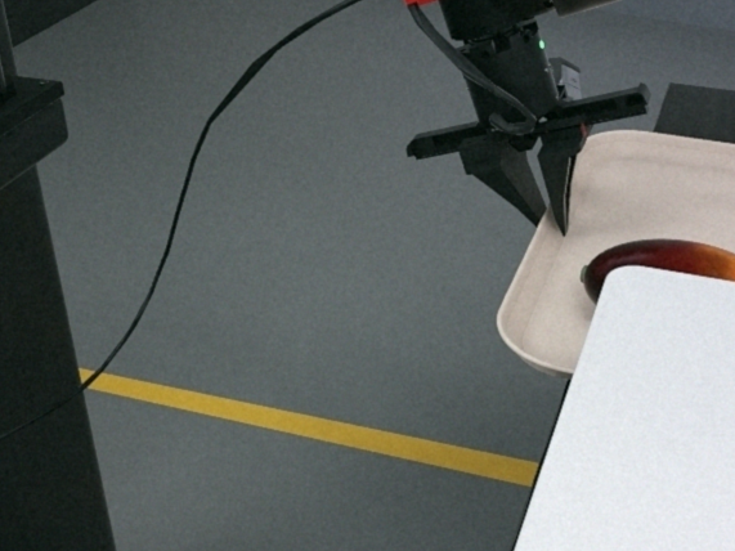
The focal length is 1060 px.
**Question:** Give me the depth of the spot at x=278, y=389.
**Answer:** approximately 2.07 m

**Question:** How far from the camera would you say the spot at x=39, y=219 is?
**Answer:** approximately 1.05 m

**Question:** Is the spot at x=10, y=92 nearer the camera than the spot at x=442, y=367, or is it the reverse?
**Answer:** the spot at x=10, y=92

